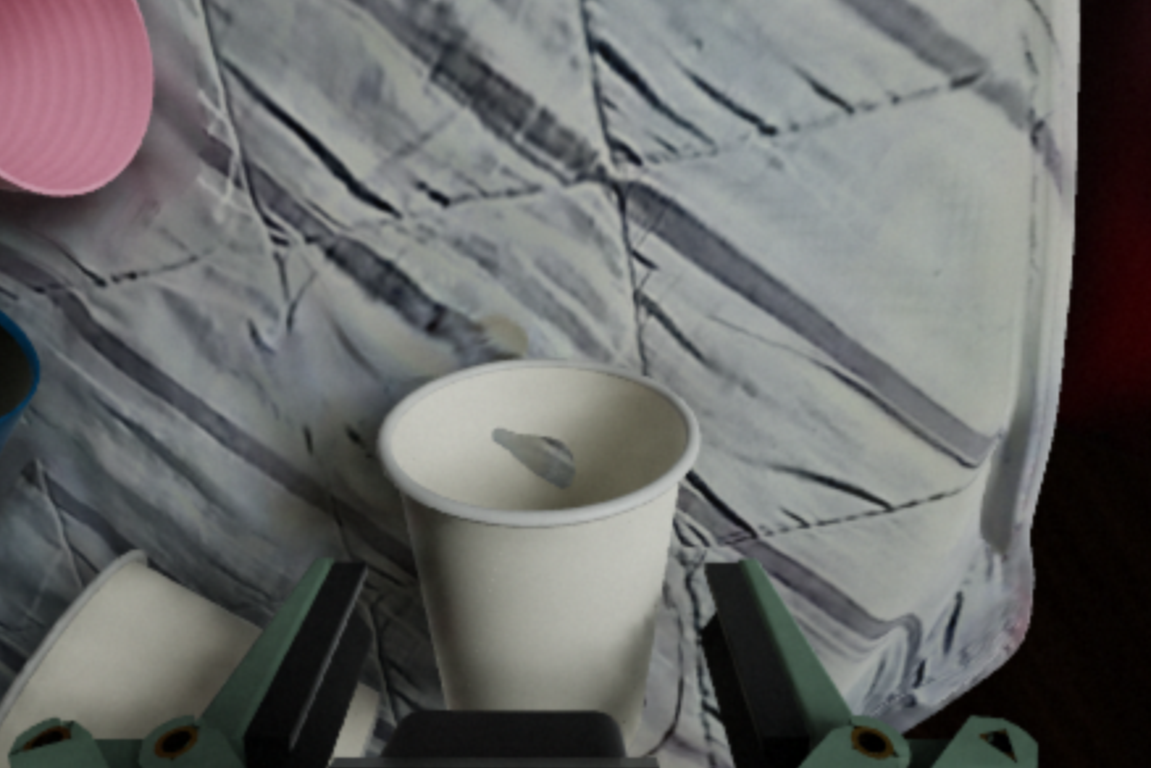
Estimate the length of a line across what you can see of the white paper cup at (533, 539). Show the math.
Real span ≈ 5.7 cm
Endpoints: (404, 512), (664, 567)
Apparent span = √((664 − 404)² + (567 − 512)²) = 266 px
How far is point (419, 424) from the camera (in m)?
0.180
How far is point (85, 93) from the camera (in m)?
0.195
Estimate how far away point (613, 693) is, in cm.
16.5
